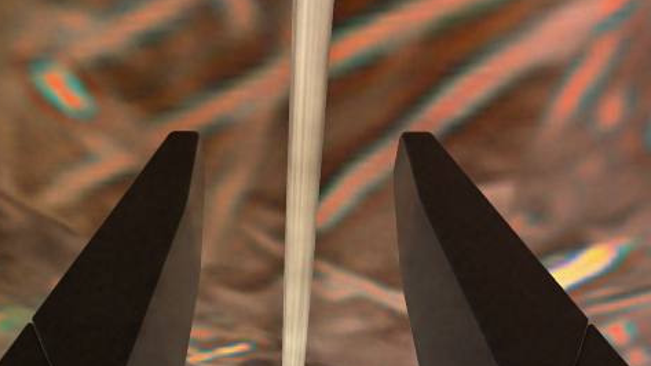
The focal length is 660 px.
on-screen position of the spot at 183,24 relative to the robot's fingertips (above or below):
Above.
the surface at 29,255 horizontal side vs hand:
Left.
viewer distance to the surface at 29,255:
13 cm.
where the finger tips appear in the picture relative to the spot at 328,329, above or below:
Above.
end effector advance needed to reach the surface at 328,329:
1 cm.
